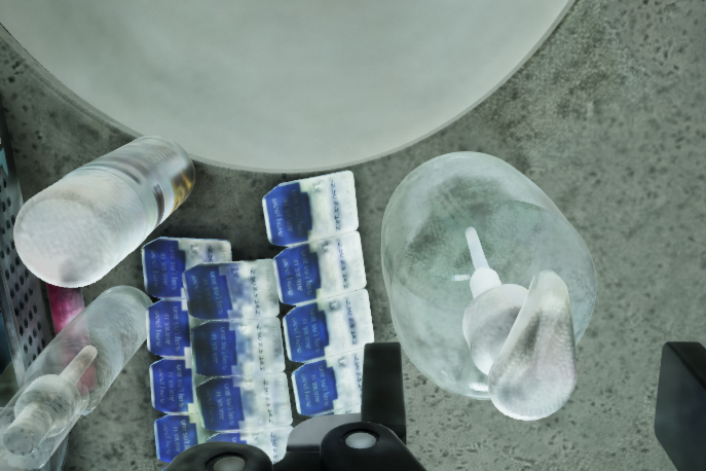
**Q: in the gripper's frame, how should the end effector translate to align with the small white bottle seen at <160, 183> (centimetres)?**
left 11.6, up 0.5

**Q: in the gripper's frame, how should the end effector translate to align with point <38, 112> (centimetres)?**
left 18.3, up 2.6

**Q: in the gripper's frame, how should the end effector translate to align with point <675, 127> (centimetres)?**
right 11.1, up 1.8

